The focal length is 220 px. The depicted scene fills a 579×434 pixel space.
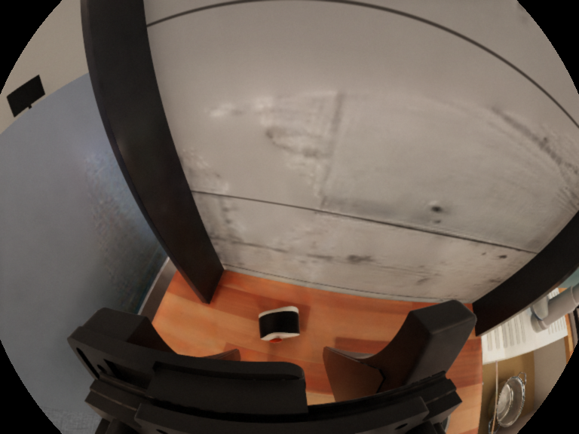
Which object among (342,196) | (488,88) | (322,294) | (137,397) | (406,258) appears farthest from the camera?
(322,294)

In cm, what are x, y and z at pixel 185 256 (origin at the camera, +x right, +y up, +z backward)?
(-8.1, -3.1, -15.3)

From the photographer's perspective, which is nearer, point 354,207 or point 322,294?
point 354,207

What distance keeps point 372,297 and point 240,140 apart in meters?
0.203

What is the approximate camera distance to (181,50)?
0.069 metres

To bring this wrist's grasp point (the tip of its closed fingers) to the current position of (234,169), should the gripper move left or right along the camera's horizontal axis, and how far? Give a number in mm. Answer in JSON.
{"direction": "left", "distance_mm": 26}

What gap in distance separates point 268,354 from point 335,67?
0.717ft

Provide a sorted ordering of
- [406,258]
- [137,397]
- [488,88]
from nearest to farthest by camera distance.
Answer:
[137,397] < [488,88] < [406,258]

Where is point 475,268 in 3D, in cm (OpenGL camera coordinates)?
(16.8, -4.7, -14.1)

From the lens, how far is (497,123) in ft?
0.197

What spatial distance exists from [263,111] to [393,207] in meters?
0.088

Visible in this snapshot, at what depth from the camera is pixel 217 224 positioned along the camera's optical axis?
167mm

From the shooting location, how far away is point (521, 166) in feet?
0.221

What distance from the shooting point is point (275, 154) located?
0.108 metres

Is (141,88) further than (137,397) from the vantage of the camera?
Yes

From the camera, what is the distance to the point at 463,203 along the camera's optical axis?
0.099 meters

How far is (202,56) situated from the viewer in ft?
0.236

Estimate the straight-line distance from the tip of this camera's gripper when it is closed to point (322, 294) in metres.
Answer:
0.093

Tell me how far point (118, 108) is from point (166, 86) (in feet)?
0.091

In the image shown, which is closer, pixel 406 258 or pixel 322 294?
pixel 406 258

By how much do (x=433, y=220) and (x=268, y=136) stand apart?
0.357 ft

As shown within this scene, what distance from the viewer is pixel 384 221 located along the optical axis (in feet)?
0.411

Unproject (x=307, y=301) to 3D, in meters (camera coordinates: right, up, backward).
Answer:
(0.019, -0.087, -0.212)

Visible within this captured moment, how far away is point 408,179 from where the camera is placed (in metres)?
0.099

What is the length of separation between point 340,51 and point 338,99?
0.021 meters

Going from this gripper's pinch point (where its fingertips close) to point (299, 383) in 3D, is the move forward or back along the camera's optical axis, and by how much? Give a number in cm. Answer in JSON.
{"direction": "back", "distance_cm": 10.4}

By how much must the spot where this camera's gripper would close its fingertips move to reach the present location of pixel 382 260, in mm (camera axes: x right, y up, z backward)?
(78, 65, -21)
